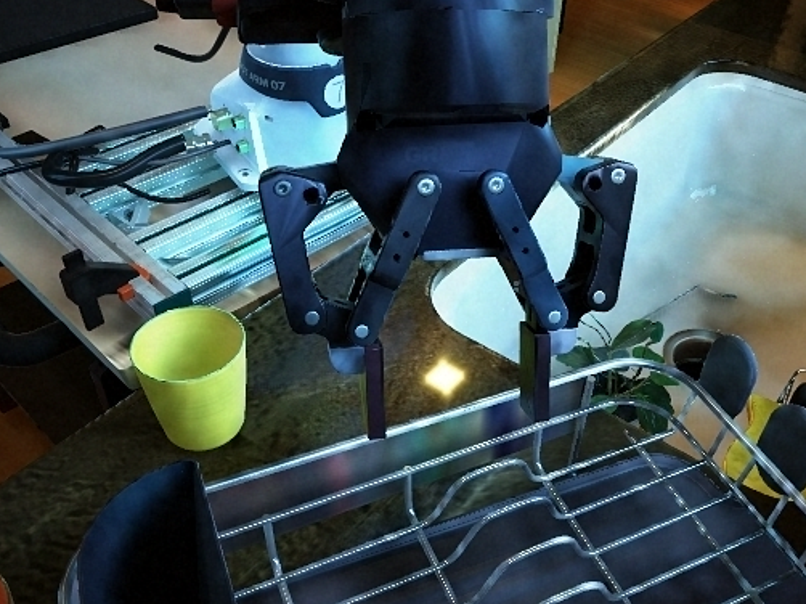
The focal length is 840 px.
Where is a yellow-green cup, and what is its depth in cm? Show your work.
Pixel: (182, 391)
Opposite edges: (172, 310), (228, 441)
Span in pixels = √((228 - 172)² + (441 - 310)²) = 142 px
Physical span ≈ 10.2 cm
Distance from the camera = focal length × physical span / span in pixels = 840 × 10.2 / 142 = 60.3 cm
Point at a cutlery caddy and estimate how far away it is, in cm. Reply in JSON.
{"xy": [124, 564], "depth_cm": 40.9}
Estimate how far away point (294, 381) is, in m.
0.667
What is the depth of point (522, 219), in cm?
30.8
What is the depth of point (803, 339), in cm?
108.6
